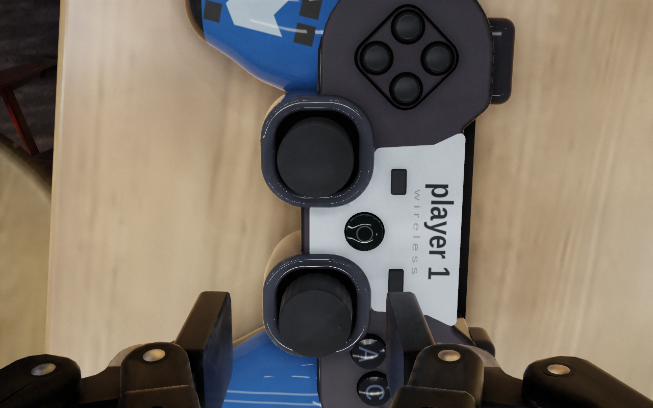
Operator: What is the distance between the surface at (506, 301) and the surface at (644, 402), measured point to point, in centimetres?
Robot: 13.3
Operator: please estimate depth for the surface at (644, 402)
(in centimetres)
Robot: 11.9
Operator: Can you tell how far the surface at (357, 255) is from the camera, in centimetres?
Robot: 20.5
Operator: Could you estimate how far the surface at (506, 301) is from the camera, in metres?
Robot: 0.251
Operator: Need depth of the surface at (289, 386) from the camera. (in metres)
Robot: 0.221
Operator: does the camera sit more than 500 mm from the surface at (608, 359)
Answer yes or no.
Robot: No
